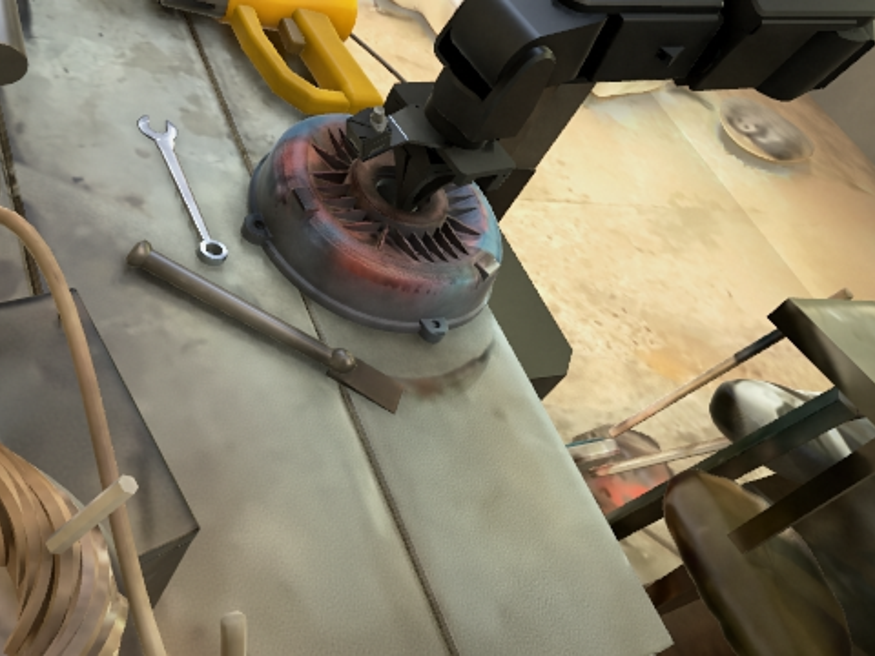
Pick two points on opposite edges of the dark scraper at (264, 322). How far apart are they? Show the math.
Actual size ≈ 22.0 cm
Edge pixels: (133, 249), (399, 398)
Size in pixels = √((399 - 133)² + (398 - 249)²) = 305 px
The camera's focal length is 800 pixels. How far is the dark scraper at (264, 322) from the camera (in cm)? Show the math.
Distance = focal length × actual size / size in pixels = 800 × 22.0 / 305 = 57.7 cm
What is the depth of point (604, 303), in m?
2.42
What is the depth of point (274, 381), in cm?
57.6
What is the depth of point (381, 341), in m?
0.65
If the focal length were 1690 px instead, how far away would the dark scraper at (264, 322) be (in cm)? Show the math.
Distance = focal length × actual size / size in pixels = 1690 × 22.0 / 305 = 121.9 cm
